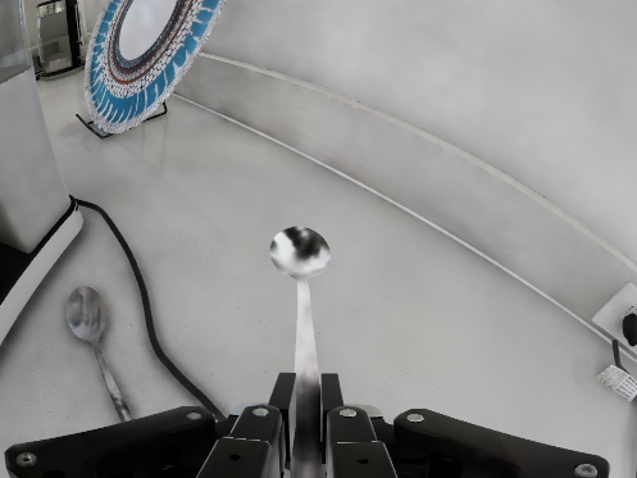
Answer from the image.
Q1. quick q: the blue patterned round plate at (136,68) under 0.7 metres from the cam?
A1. Yes

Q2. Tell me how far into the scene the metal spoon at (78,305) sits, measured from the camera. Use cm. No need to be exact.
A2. 23

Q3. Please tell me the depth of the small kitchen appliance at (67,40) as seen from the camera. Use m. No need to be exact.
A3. 0.62

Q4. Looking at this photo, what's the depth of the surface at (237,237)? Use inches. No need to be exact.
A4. 13

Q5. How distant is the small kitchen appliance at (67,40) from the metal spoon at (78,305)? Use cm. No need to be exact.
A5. 92

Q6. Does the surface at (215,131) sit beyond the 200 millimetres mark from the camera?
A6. Yes

